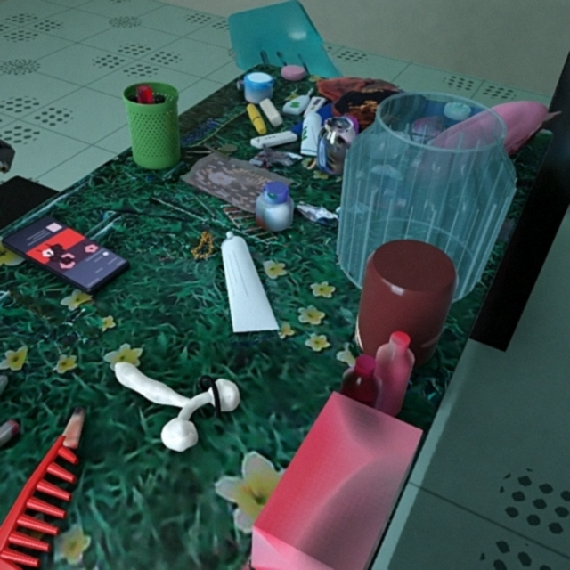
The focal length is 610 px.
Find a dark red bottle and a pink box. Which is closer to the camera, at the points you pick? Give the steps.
Dark red bottle: pixel (369, 387), depth ≈ 54.5 cm
Pink box: pixel (351, 476), depth ≈ 48.9 cm
Compare the depths: 48.9 < 54.5
Closer to the camera: pink box
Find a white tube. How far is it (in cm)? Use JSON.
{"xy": [246, 277], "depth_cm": 73.7}
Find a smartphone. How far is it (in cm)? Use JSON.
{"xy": [28, 241], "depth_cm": 78.7}
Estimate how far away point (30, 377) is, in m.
0.636
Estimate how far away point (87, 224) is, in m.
0.837
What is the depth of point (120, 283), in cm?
75.1
